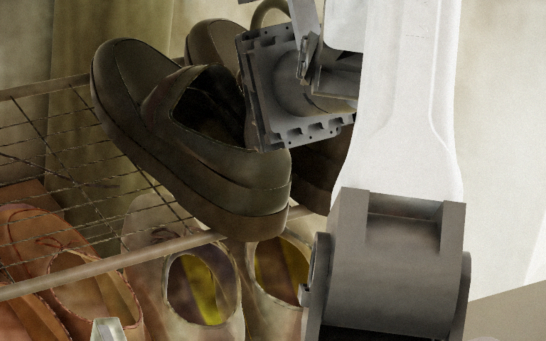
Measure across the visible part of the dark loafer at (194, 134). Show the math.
Physical size ~ 11.9 cm
Opposite edges: (154, 178), (239, 86)
Apparent size = sqrt((239 - 154)**2 + (178 - 86)**2) = 125 px
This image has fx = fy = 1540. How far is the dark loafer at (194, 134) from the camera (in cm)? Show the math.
Distance from the camera = focal length * physical size / apparent size = 1540 * 11.9 / 125 = 146.6 cm
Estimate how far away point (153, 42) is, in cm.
181.9
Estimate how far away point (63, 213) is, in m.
1.925
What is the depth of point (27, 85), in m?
1.564
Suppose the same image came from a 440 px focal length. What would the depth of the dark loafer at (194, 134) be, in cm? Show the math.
Distance from the camera = focal length * physical size / apparent size = 440 * 11.9 / 125 = 41.9 cm
